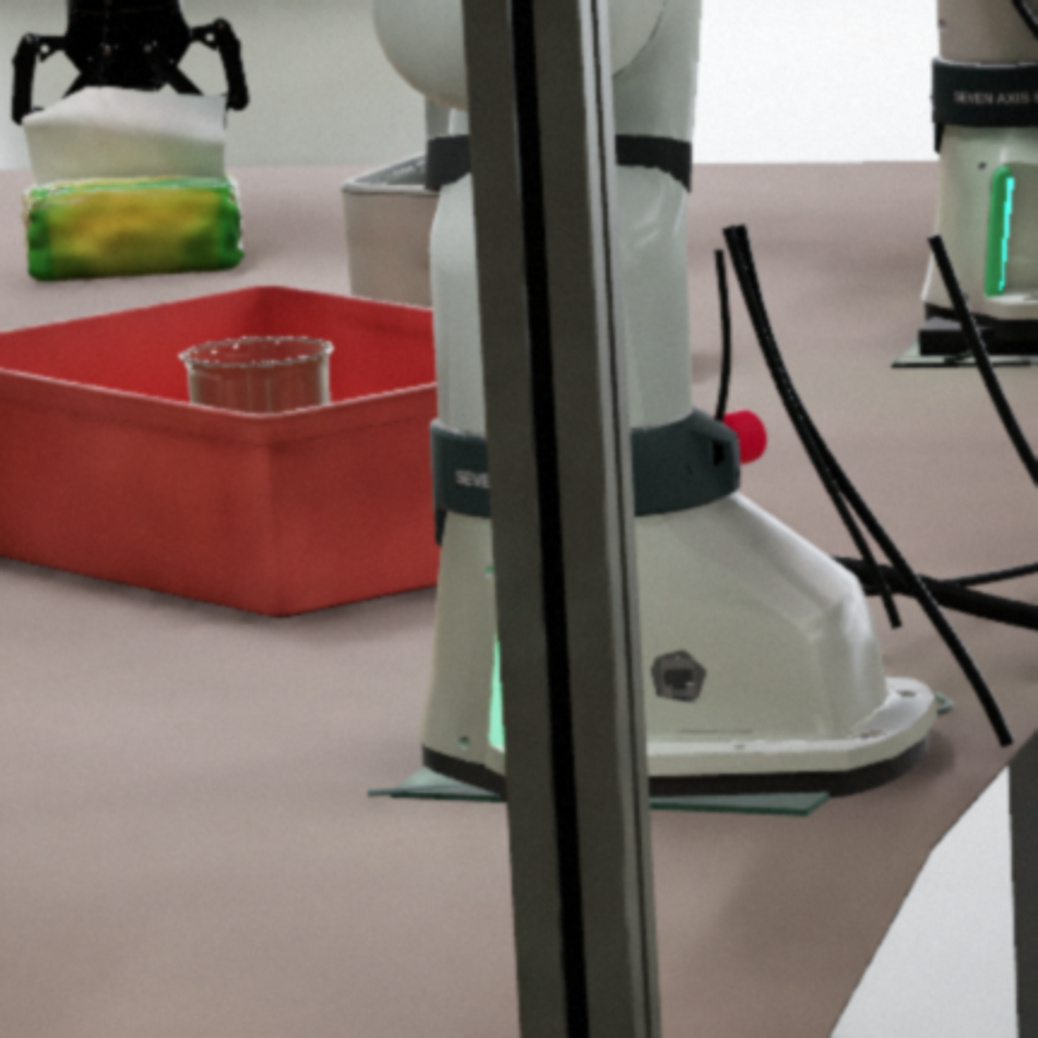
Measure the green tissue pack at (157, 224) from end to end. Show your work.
Real span ~ 13.8 cm
Edges: (24, 233), (242, 219)
Apparent span = sqrt((242 - 24)**2 + (233 - 219)**2) = 218 px
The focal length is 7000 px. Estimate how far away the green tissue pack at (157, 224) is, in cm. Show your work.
Distance from the camera = focal length * real span / apparent span = 7000 * 13.8 / 218 = 443.1 cm
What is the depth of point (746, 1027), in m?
2.612
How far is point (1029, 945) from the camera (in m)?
3.572
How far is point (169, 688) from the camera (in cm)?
324.4
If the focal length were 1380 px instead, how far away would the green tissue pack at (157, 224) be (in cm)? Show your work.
Distance from the camera = focal length * real span / apparent span = 1380 * 13.8 / 218 = 87.4 cm
